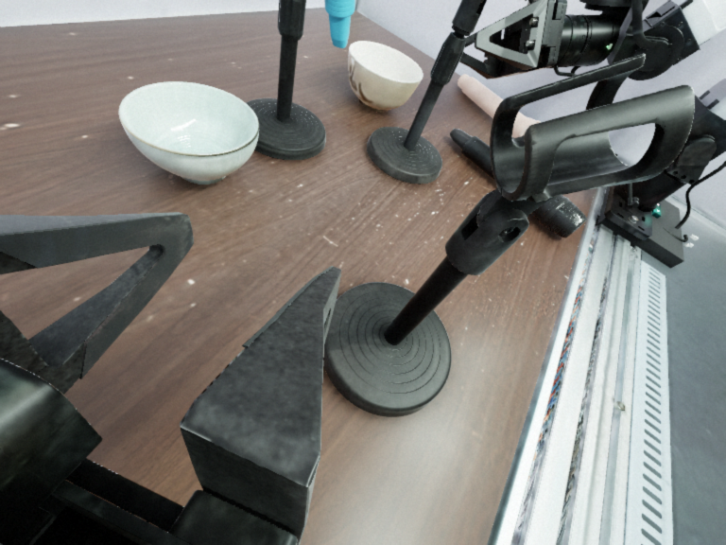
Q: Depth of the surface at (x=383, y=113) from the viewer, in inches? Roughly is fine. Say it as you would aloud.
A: twenty inches
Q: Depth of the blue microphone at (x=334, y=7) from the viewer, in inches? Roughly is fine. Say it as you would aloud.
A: twelve inches
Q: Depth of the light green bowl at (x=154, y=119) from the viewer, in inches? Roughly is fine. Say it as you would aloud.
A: eleven inches
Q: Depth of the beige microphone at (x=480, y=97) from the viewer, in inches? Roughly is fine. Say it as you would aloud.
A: twenty-four inches
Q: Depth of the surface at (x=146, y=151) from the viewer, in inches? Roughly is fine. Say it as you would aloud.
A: ten inches
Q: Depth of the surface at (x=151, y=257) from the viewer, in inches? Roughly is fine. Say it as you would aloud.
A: five inches
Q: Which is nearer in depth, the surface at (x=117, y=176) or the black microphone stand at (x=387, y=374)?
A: the black microphone stand at (x=387, y=374)
